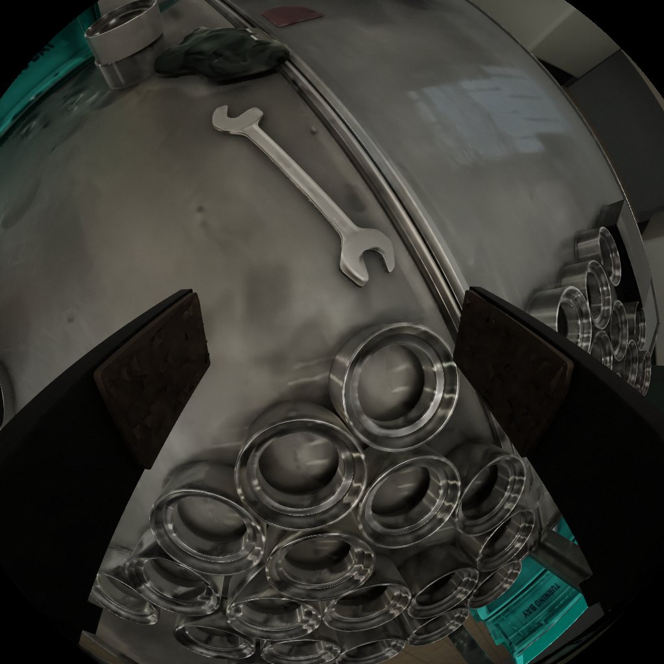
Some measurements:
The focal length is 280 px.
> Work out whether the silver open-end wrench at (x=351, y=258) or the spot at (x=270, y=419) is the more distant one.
silver open-end wrench at (x=351, y=258)
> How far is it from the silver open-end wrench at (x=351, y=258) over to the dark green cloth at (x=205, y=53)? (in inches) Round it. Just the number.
9
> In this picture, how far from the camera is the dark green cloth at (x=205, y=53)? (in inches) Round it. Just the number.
5
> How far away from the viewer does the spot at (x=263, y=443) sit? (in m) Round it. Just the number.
0.14
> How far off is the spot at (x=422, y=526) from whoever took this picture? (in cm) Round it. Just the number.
16
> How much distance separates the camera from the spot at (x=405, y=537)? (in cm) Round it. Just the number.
15
